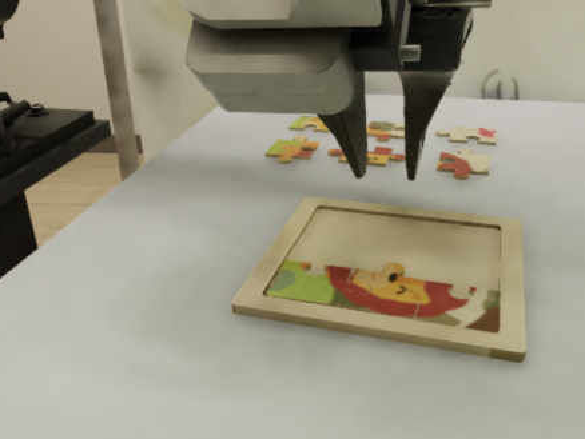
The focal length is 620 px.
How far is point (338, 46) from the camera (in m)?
0.15
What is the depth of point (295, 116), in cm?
48.2
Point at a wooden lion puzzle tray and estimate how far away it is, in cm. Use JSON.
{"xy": [326, 240], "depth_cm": 29.3}
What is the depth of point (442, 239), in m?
0.29
